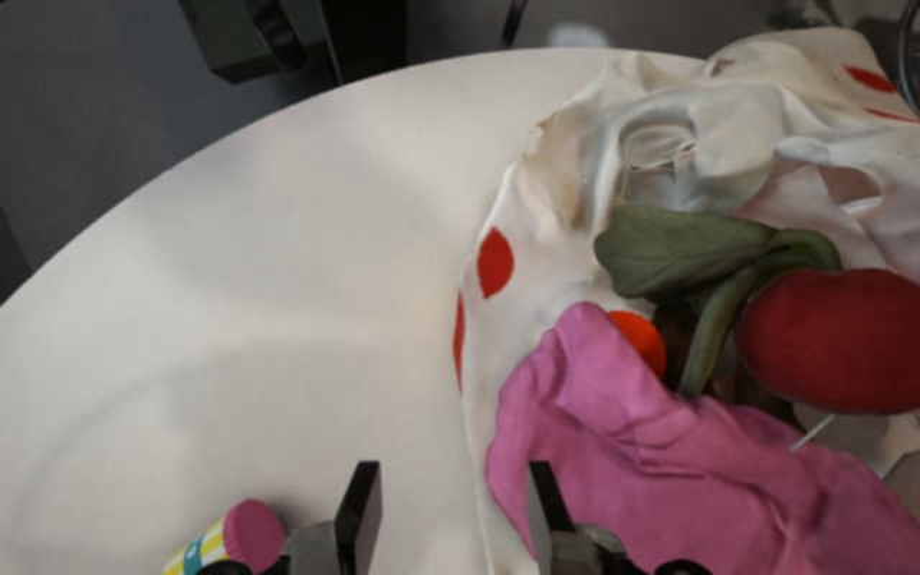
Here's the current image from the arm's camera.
Query: Under 6.8 cm from my fingertips to the dark red toy located at (x=854, y=342)?
Result: nope
Query: Under 9 cm from my fingertips to the point at (x=802, y=489)?
Result: nope
Query: Under 20 cm from my fingertips to the point at (x=621, y=523)?
Result: yep
Query: Under 10 cm from my fingertips to the point at (x=121, y=339)?
Result: nope
